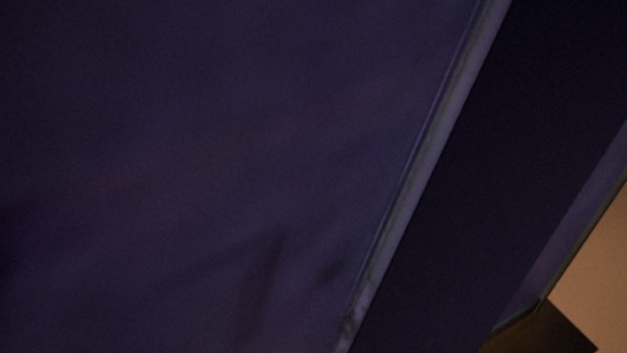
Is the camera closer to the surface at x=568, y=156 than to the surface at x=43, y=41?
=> no
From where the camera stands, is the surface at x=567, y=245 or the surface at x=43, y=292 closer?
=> the surface at x=43, y=292
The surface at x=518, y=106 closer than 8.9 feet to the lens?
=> yes
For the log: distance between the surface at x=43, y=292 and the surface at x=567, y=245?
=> roughly 8.2 feet
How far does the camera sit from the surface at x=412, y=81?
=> roughly 5.8 feet
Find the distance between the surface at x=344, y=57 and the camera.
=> roughly 5.1 feet
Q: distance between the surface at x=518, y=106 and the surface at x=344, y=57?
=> roughly 2.2 feet
